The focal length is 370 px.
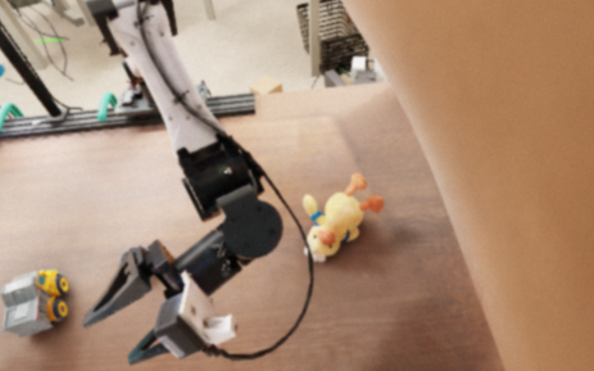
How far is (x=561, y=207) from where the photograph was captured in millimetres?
260

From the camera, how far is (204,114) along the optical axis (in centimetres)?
42.4

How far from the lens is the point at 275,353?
52.9cm

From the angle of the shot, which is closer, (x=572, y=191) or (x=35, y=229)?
(x=572, y=191)

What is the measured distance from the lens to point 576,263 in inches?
10.50

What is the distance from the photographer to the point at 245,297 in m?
0.585

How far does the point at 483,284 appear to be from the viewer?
497 mm

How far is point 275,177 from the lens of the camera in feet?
2.393

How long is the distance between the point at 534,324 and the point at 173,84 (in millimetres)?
451

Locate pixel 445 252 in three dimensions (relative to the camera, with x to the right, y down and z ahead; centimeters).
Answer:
(24.4, 10.9, 60.3)

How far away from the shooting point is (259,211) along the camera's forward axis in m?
0.350

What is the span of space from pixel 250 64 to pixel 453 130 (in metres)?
2.044

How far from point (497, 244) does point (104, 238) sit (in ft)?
2.049

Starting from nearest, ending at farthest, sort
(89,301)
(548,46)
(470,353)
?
(548,46), (470,353), (89,301)

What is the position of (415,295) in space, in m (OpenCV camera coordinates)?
(0.180, 0.168, 0.563)

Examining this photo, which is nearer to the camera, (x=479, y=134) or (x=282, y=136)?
(x=479, y=134)

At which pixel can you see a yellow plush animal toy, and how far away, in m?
[339,209], 0.590 m

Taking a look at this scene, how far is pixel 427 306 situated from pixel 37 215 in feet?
2.352
